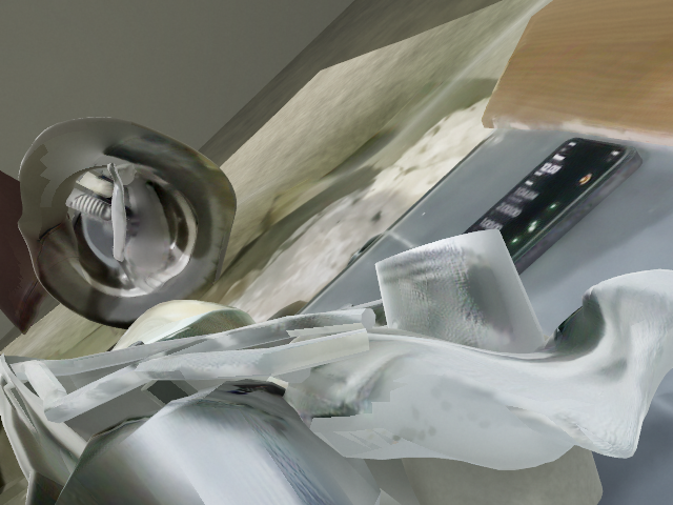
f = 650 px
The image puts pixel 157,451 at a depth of 18 cm.
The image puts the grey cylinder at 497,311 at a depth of 24 cm.
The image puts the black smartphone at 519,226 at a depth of 44 cm.
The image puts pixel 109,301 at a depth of 131 cm.
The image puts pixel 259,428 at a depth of 18 cm.
